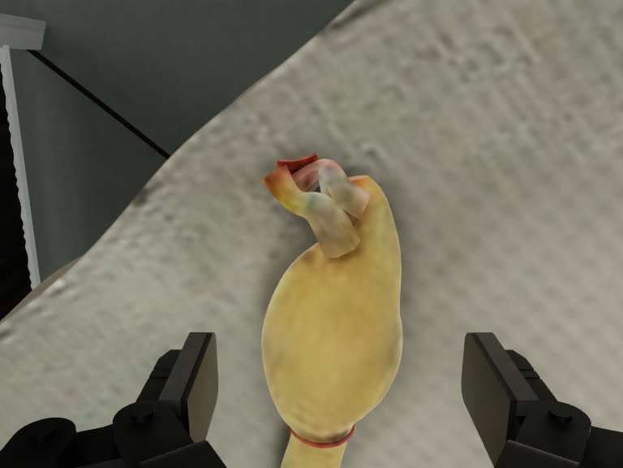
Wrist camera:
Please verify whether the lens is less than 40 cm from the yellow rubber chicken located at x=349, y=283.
Yes.

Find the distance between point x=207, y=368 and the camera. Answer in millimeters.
Its depth is about 150 mm.

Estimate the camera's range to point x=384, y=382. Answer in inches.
I'd say 6.7 in.

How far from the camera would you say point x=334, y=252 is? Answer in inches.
Estimated at 6.3 in.

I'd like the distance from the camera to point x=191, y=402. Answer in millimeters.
About 130 mm.

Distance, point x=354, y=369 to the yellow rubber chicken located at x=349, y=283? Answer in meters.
Somewhere around 0.025 m.

